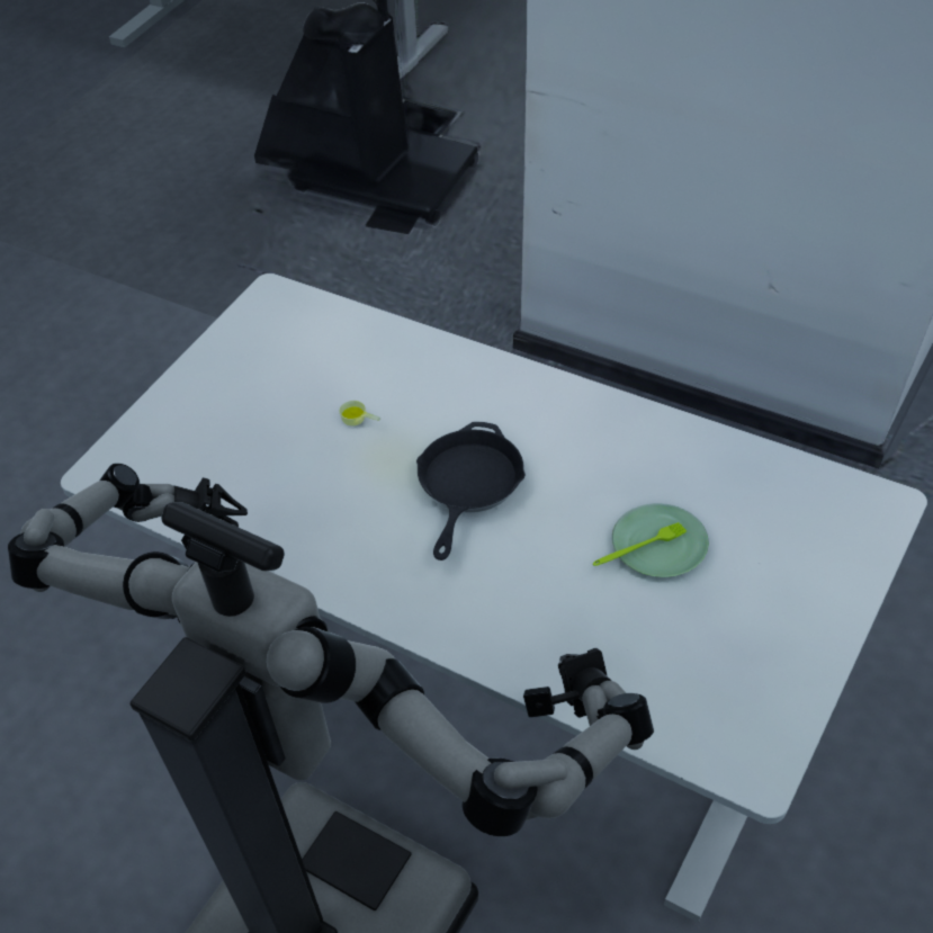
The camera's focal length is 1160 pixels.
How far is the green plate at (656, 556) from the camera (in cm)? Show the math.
True span: about 18.2 cm
Edge pixels: (612, 540), (709, 540)
Span in the image = 709 - 612 = 97 px
Depth = focal length * true span / span in the image = 1160 * 18.2 / 97 = 217.6 cm
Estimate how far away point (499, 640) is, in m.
2.163
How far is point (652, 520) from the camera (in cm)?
228.9
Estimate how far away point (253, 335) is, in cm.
275.7
